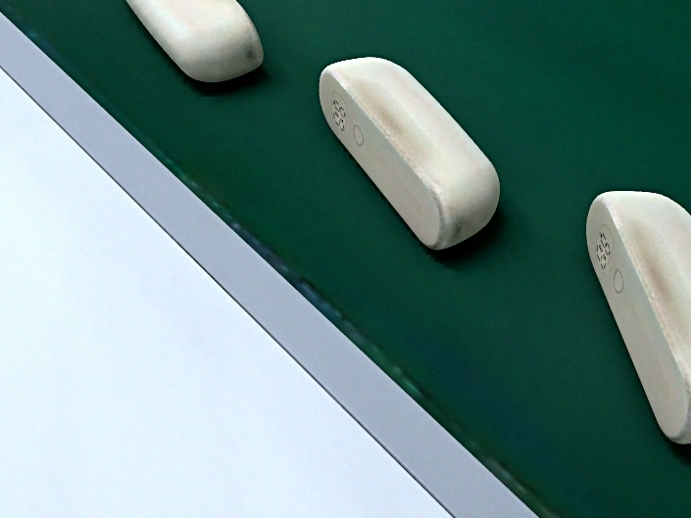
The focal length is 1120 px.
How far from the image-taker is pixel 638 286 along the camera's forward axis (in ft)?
1.338

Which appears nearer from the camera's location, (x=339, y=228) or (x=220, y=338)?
(x=220, y=338)

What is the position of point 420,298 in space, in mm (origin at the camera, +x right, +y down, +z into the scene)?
(30, 16, 450)

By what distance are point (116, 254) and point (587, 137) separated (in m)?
0.216

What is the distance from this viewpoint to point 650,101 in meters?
0.519

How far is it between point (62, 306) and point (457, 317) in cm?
16.1

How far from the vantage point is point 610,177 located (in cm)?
48.8

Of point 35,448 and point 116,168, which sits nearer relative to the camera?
point 35,448

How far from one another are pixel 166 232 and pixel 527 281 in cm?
15.5

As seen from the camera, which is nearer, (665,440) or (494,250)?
(665,440)

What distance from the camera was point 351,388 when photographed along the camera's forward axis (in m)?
0.422

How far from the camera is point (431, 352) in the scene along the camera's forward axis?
1.418 feet

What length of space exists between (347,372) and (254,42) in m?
0.180

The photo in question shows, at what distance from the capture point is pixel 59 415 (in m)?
0.422

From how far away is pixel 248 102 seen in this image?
1.750 ft

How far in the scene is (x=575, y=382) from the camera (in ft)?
1.376

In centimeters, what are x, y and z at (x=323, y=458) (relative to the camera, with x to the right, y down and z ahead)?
(-0.8, 7.2, 40.4)
